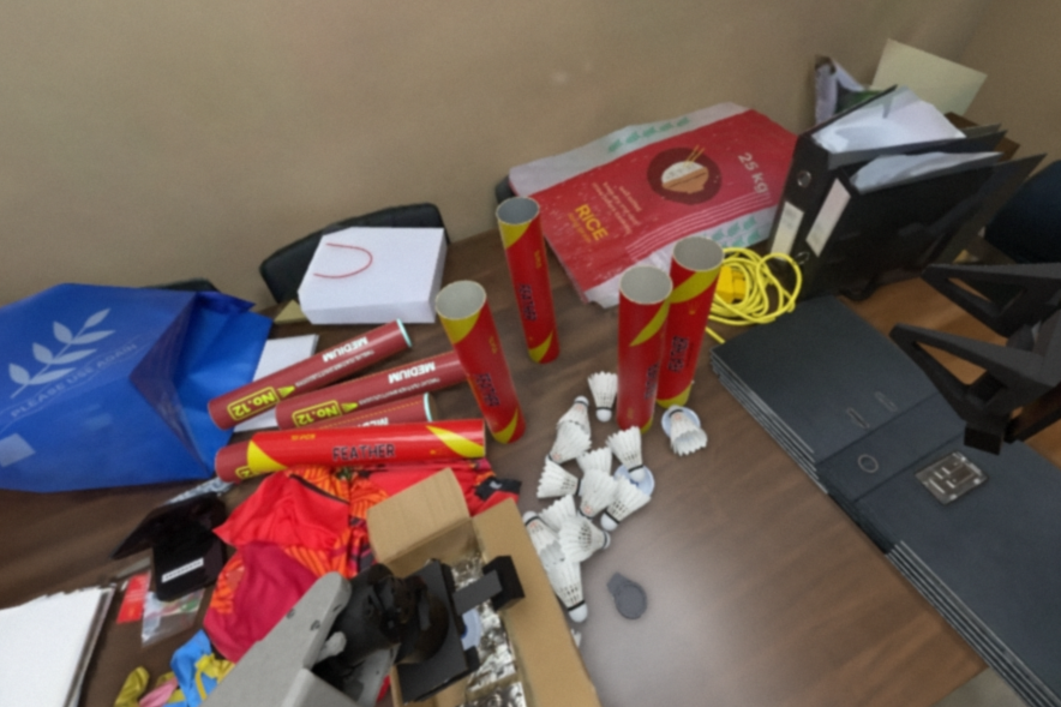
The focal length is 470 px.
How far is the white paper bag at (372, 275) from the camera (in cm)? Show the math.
Actual span ≈ 28.1 cm
Edges: (304, 275), (442, 275)
Apparent span = 442 − 304 = 138 px
Depth = focal length × actual span / apparent span = 470 × 28.1 / 138 = 95.7 cm
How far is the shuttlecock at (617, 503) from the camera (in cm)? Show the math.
Actual span ≈ 7.5 cm
Edges: (601, 524), (634, 484)
Apparent span = √((634 − 601)² + (524 − 484)²) = 52 px
Depth = focal length × actual span / apparent span = 470 × 7.5 / 52 = 67.8 cm
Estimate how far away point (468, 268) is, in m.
1.052
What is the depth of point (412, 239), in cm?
102.4
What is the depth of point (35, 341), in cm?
76.4
